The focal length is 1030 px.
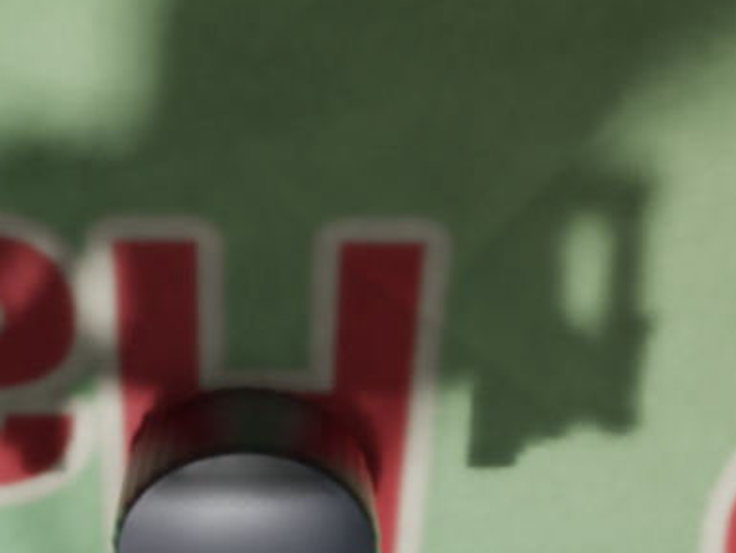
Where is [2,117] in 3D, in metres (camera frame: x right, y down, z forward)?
(-0.049, -0.021, 0.137)

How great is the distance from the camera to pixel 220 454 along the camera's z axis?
14.2 cm

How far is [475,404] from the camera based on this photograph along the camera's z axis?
16.2cm

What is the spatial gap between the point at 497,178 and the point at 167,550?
0.071m

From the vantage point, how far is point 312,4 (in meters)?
0.136

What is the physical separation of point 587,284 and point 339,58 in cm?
4.9

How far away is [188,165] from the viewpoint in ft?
0.468

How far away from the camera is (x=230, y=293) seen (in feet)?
0.494

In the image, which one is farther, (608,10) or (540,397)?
(540,397)

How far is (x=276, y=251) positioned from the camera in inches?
5.86

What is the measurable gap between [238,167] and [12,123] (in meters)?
0.031

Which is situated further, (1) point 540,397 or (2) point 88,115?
(1) point 540,397

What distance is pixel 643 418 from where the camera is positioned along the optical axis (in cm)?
16.6

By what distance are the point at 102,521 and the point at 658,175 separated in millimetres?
100

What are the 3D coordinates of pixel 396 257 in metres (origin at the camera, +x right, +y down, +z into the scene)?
(0.004, -0.003, 0.151)

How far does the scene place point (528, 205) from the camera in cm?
15.0
